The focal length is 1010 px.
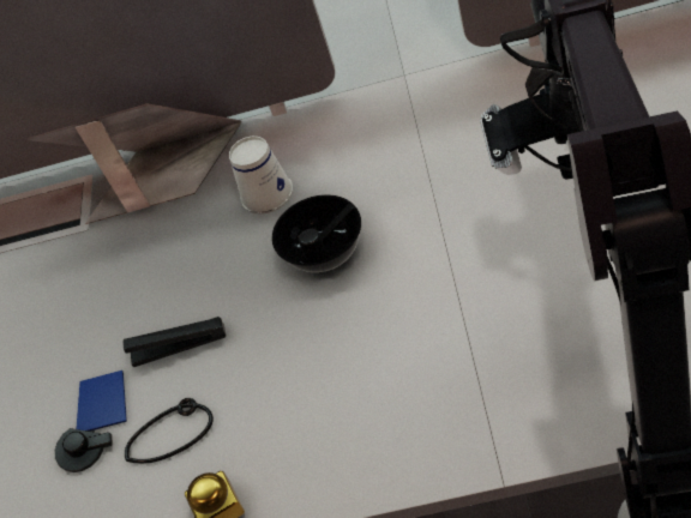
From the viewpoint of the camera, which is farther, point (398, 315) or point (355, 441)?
point (398, 315)

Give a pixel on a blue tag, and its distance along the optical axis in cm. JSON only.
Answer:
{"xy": [98, 407], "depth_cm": 126.2}

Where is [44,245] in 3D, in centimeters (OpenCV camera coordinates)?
(-44.2, -2.0, 148.4)

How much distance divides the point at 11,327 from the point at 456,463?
0.664 meters

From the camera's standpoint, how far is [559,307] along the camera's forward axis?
1197 millimetres

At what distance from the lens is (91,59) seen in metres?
1.425

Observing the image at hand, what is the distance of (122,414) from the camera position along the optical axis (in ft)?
4.088

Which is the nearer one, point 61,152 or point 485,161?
point 485,161

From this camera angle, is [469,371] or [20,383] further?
[20,383]

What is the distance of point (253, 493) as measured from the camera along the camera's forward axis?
113.7 centimetres

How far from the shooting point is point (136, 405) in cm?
125.5

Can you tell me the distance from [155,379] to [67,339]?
160 mm

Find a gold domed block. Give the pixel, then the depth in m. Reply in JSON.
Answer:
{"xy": [206, 488], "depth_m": 1.099}

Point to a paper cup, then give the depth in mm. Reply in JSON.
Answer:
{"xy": [258, 182], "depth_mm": 1379}

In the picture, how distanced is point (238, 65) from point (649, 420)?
843 millimetres

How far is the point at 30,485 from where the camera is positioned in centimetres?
121.8

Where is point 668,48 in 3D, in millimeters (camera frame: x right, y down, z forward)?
(455, -297, 1429)

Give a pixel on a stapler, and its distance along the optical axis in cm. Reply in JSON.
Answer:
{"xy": [143, 344], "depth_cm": 127.1}

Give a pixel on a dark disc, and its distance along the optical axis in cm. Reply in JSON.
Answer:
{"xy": [76, 459], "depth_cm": 121.7}

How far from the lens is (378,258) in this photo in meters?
1.313

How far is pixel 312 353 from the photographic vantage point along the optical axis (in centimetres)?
124.2

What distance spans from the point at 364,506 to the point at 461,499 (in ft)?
0.345
